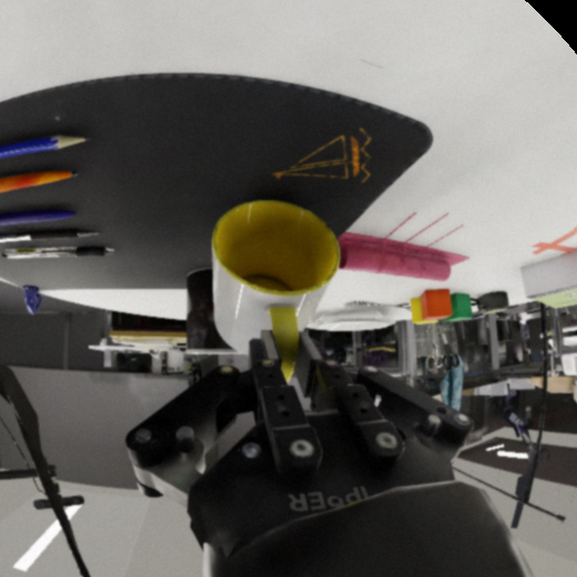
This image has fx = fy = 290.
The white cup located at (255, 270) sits 27 cm from the camera.
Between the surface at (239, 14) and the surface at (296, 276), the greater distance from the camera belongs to the surface at (296, 276).
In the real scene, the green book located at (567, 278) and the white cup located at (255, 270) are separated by 43 cm, point to point.
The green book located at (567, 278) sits 29 cm from the camera.
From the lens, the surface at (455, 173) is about 17 cm away.
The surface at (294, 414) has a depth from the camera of 9 cm.
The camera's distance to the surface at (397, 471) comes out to 7 cm.
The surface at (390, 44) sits 9 cm from the camera.
